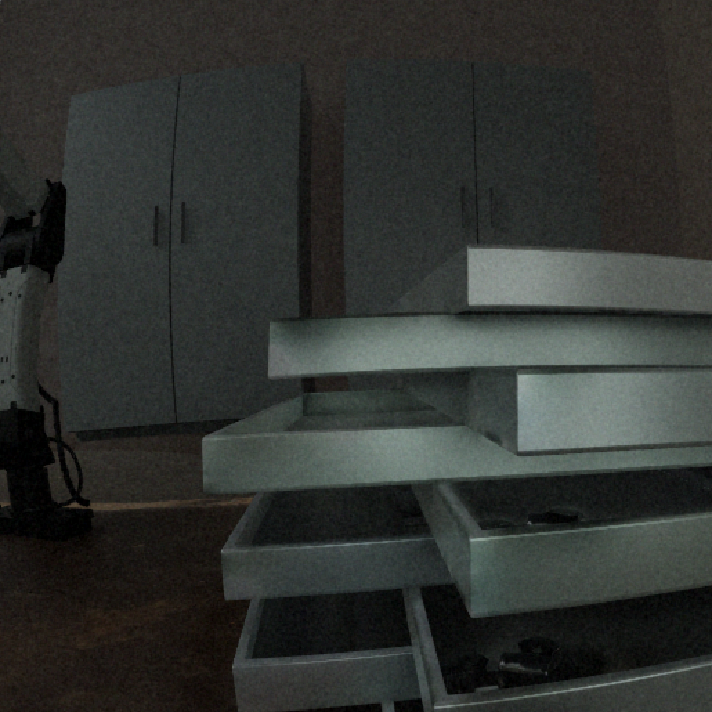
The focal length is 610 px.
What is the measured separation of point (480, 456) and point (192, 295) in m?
1.869

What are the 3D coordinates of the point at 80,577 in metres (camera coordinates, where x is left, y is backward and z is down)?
(0.299, -0.570, 0.214)

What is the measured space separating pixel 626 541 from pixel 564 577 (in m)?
0.027

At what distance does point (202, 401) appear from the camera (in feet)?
6.670

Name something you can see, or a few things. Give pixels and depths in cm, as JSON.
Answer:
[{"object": "metal panel", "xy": [541, 281], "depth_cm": 25.1}]

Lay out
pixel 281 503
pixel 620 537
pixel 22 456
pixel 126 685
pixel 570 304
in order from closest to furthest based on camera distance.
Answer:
pixel 620 537 → pixel 570 304 → pixel 126 685 → pixel 281 503 → pixel 22 456

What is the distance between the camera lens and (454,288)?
0.274 m

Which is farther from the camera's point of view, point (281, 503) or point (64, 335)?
point (64, 335)

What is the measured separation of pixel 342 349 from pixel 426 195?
1.836 metres

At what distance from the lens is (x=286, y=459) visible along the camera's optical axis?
300 millimetres

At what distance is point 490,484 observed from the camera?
0.409 metres

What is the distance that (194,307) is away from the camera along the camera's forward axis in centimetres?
203.8

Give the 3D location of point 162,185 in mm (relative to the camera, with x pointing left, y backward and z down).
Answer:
(696, -2048, -607)

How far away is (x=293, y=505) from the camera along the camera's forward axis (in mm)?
498

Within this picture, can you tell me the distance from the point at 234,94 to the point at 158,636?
2007mm

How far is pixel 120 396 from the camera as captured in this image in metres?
2.041

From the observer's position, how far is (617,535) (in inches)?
7.72

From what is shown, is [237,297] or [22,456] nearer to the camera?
[22,456]
